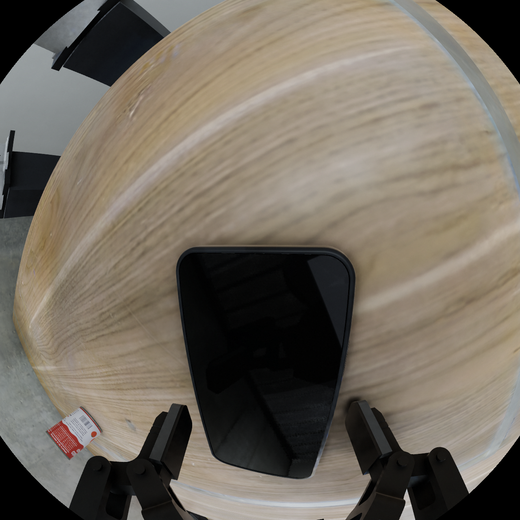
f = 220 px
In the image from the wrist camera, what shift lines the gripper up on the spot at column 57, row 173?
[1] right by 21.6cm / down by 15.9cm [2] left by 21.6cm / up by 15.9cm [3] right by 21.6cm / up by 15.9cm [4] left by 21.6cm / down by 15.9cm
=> [2] left by 21.6cm / up by 15.9cm
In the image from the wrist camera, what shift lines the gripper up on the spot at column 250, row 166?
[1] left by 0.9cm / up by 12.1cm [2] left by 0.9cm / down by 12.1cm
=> [1] left by 0.9cm / up by 12.1cm
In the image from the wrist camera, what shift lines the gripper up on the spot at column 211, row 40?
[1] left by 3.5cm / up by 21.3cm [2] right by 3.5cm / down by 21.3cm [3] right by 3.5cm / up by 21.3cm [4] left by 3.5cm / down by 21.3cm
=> [1] left by 3.5cm / up by 21.3cm
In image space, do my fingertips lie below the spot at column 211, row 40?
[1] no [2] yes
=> [2] yes
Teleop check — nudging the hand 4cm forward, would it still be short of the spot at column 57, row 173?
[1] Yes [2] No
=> [1] Yes
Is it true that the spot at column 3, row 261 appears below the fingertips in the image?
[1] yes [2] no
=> [2] no
